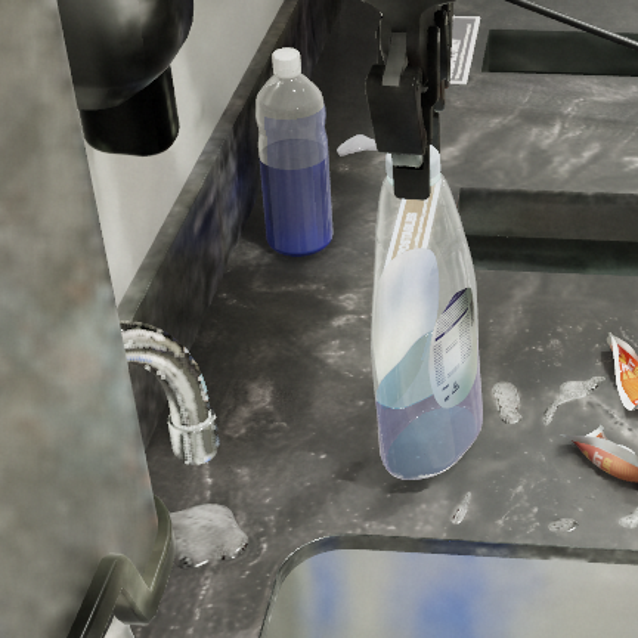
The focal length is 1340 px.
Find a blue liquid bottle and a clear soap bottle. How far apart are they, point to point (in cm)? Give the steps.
Blue liquid bottle: pixel (288, 189), depth ≈ 113.0 cm
Clear soap bottle: pixel (414, 402), depth ≈ 86.8 cm
Difference across the image ≈ 20.1 cm
Depth difference = 113.0 − 86.8 = 26.2 cm
Distance = √(difference across the image² + depth difference²) = √(20.1² + 26.2²) = 33.0 cm
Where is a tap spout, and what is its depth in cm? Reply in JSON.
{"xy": [169, 361], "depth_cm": 59.9}
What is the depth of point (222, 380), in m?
1.027
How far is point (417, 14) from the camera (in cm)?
72.1
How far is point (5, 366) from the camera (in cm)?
29.8
